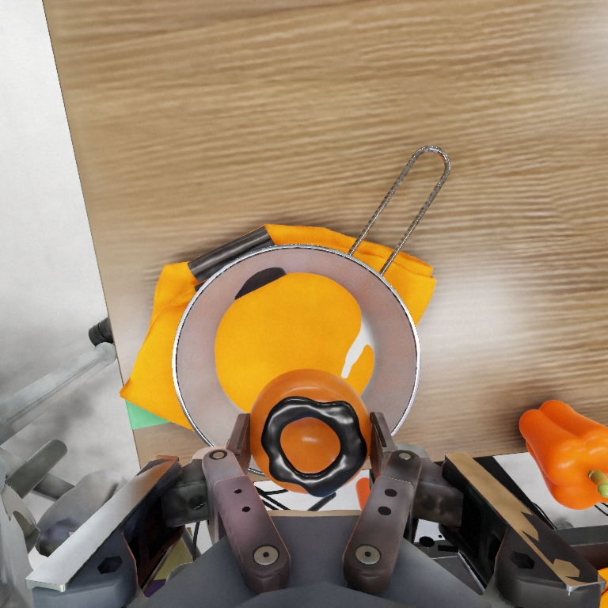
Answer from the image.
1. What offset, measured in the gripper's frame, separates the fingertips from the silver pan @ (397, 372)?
Right by 0.051 m, up by 0.016 m and forward by 0.039 m.
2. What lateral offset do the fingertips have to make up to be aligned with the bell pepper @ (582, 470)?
Right by 0.148 m.
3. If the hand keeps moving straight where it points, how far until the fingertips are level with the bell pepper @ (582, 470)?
0.015 m.
